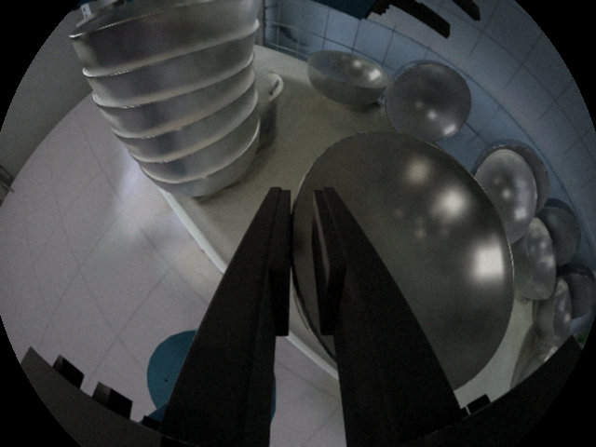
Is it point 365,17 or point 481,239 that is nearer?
point 481,239

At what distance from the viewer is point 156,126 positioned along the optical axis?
0.090 meters

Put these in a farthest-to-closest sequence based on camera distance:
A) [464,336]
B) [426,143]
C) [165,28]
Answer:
1. [426,143]
2. [464,336]
3. [165,28]

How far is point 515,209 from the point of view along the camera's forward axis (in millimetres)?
182

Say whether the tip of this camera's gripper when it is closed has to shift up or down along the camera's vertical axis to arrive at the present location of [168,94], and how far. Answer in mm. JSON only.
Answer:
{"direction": "up", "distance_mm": 61}

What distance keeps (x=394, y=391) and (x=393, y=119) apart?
293 millimetres

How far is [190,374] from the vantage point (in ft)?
0.056

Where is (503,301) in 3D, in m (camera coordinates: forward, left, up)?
(0.066, -0.101, -0.038)

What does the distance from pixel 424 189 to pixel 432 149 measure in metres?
0.024

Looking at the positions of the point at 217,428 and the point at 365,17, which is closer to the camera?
the point at 217,428

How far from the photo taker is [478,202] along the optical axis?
0.300 ft

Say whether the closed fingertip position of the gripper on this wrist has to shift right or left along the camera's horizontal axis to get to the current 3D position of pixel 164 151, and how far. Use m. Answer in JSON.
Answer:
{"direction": "left", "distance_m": 0.082}

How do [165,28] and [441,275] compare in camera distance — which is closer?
[165,28]

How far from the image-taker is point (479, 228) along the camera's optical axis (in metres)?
0.092

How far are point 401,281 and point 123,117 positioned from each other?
17.7 cm

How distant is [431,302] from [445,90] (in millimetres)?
267

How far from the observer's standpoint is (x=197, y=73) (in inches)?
3.02

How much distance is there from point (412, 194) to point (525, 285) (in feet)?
0.789

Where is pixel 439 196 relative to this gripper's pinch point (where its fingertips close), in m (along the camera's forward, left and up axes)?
(0.030, -0.081, 0.014)

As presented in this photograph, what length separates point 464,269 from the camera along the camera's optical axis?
0.094 metres

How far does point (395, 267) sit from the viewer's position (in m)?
0.110

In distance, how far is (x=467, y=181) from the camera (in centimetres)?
9.3

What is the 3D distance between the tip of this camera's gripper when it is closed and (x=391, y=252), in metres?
0.066

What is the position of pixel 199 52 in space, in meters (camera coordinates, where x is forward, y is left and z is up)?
(0.066, 0.043, 0.075)

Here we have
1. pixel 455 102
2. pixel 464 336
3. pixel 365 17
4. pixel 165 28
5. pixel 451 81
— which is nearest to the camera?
pixel 165 28

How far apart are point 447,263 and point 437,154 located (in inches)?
2.44

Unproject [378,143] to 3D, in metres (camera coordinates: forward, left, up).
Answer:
(0.096, -0.040, 0.039)
